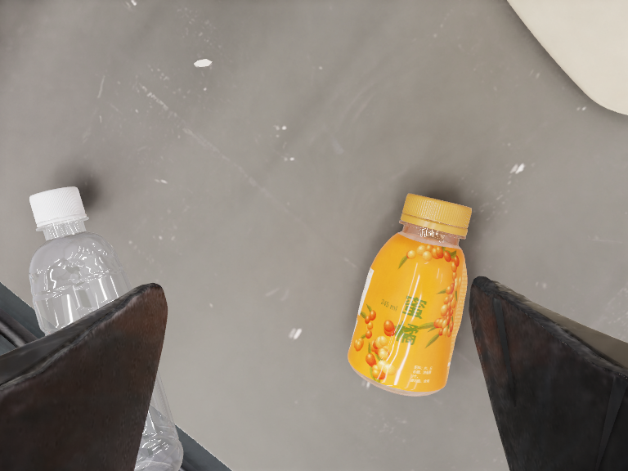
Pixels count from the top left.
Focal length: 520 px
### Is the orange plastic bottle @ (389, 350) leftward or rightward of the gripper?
Right.

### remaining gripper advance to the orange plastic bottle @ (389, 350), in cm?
5.7 cm.

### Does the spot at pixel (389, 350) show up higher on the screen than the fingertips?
No.

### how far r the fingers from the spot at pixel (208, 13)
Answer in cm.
26.7 cm.

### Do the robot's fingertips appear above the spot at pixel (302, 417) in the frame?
Yes.

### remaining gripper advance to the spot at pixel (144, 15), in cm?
25.5 cm.

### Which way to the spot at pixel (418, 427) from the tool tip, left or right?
Right.

